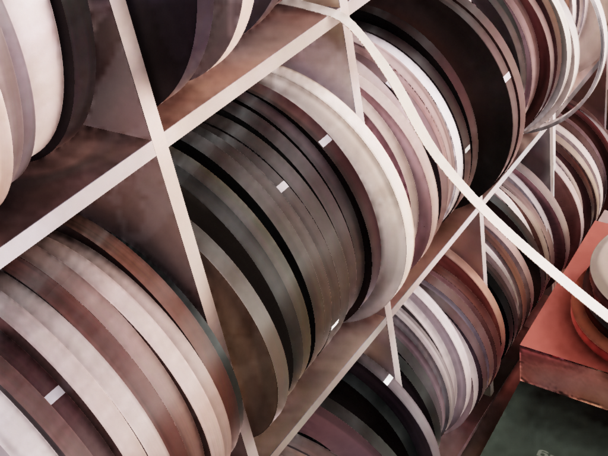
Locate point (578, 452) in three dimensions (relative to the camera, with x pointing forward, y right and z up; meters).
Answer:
(1.638, 0.568, -0.463)

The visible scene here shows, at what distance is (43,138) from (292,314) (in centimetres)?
37.8

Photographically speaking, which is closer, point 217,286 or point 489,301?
point 217,286

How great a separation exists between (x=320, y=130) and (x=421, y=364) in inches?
24.66

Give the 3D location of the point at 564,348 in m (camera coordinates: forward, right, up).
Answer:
(1.540, 0.507, -0.235)

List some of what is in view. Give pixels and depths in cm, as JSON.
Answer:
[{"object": "dark grey roll", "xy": [224, 124], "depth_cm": 101.8}, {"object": "trim roll", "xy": [427, 349], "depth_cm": 149.0}]

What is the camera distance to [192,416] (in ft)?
2.783

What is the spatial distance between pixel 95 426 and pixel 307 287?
0.311 meters

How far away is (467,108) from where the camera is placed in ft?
4.066

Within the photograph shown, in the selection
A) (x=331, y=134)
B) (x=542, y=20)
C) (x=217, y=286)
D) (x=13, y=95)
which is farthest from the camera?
(x=542, y=20)

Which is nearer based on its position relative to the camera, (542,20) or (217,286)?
(217,286)

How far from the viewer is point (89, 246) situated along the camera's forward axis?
0.870 meters

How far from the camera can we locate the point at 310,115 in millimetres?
1061

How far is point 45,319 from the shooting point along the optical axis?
2.561ft

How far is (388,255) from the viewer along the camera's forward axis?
1.121 metres

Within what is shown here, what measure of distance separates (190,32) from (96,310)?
29.9 centimetres

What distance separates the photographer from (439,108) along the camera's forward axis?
1.205m

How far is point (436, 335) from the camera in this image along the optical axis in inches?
59.44
